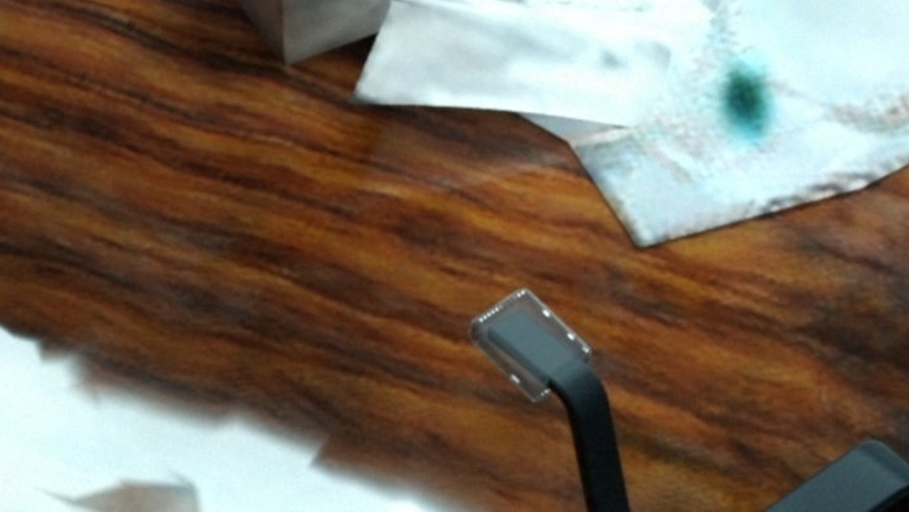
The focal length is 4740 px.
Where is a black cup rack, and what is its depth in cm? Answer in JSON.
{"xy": [559, 365], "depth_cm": 84.5}
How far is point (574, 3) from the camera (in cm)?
111.2
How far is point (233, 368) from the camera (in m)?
1.04
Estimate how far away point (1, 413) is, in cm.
103.1
